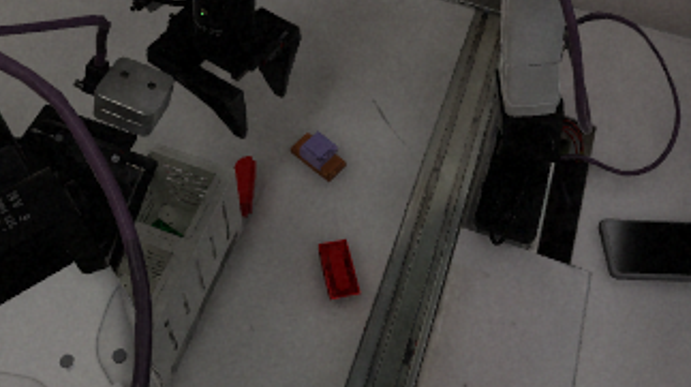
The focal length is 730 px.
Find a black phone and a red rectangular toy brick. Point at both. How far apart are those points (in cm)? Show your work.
Black phone: at (630, 244), depth ≈ 82.3 cm
Red rectangular toy brick: at (334, 276), depth ≈ 77.6 cm
Gap across the image ≈ 33.6 cm
Depth gap = 82.3 - 77.6 = 4.7 cm
Distance = √(gap across the image² + depth gap²) = √(33.6² + 4.7²) = 33.9 cm
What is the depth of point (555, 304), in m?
0.786
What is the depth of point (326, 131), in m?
0.914
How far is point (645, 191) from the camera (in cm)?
87.7
